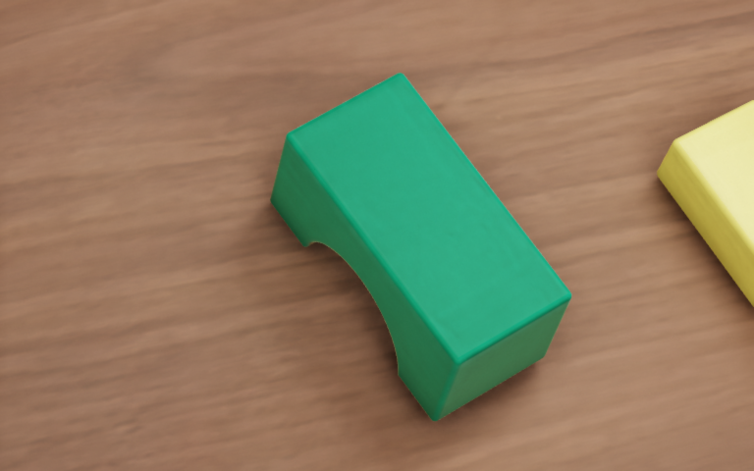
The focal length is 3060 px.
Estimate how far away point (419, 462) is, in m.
0.616
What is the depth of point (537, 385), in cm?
63.0
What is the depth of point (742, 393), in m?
0.638
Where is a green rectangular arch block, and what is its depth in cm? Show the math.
Position in the image: (365, 198)
Opposite edges: (322, 113), (514, 374)
Size in the image = √((514 − 322)² + (374 − 113)²) = 324 px
Physical size ≈ 6.5 cm
Distance from the camera = focal length × physical size / size in the image = 3060 × 6.5 / 324 = 61.4 cm
